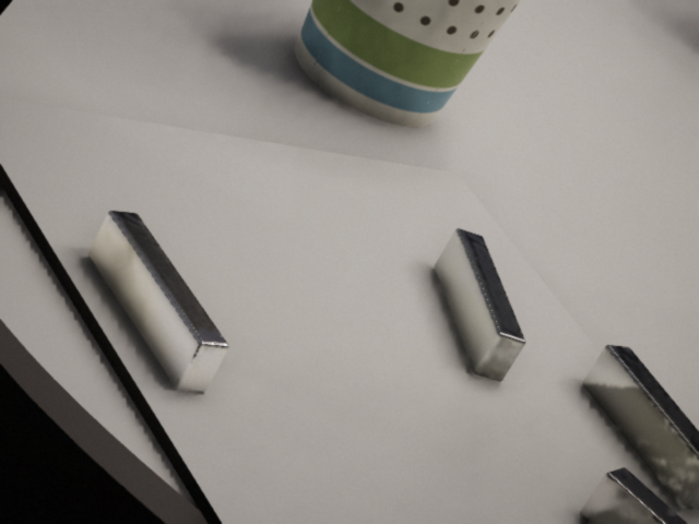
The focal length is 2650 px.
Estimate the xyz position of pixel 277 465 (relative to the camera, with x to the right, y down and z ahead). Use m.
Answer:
(-0.019, 0.055, 0.718)

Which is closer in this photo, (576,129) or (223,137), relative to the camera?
(223,137)

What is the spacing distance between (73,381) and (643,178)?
366 mm

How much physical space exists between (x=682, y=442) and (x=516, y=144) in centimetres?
21.5

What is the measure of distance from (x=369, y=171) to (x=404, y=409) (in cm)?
14.6

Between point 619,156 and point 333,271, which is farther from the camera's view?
point 619,156

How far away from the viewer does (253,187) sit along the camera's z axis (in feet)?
2.79

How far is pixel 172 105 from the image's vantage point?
88.5 centimetres

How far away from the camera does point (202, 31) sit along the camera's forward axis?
947 millimetres

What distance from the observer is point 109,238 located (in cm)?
75.6

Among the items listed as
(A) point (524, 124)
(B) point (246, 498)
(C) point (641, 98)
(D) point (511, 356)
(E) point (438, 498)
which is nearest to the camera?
(B) point (246, 498)

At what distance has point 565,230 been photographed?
948mm

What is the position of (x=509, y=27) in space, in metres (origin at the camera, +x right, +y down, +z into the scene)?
(0.066, -0.097, 1.092)

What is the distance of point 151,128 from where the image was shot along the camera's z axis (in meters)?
0.85

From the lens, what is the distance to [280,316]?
78.8cm

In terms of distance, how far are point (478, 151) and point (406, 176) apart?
0.219 feet

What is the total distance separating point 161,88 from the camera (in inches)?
35.09
